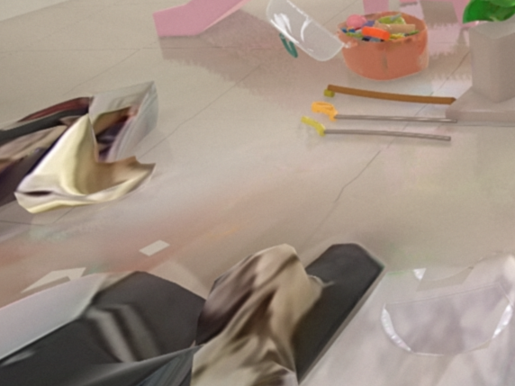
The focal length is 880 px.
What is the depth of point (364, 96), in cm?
289.2
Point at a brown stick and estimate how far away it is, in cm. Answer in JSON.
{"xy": [438, 101], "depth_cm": 273.0}
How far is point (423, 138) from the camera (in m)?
2.529
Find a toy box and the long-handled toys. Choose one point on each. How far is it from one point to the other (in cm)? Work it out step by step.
Toy box: at (411, 57), depth ~ 298.7 cm
Long-handled toys: at (332, 112), depth ~ 278.6 cm
Gap across the image ~ 34.9 cm
Depth gap = 298.7 - 278.6 = 20.1 cm
Straight-line distance = sqrt(gap across the image**2 + depth gap**2) = sqrt(34.9**2 + 20.1**2) = 40.3 cm
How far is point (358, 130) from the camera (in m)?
2.630
